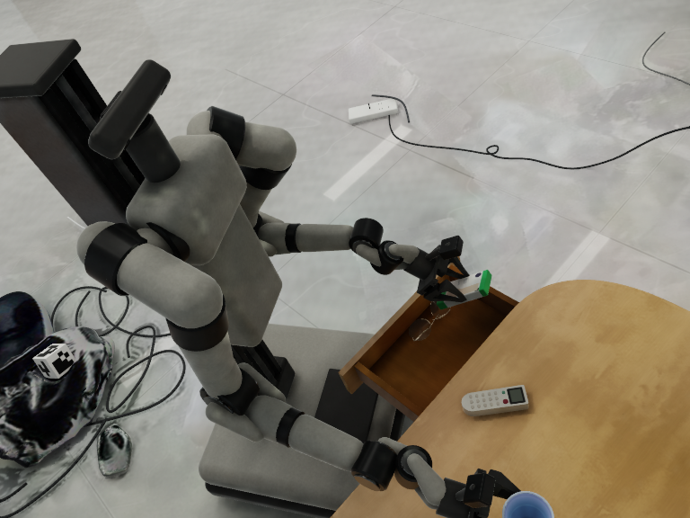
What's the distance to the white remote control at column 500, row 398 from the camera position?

about 1.15 m

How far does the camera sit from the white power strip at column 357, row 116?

about 2.55 m

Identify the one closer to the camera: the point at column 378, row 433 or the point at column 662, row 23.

the point at column 378, row 433

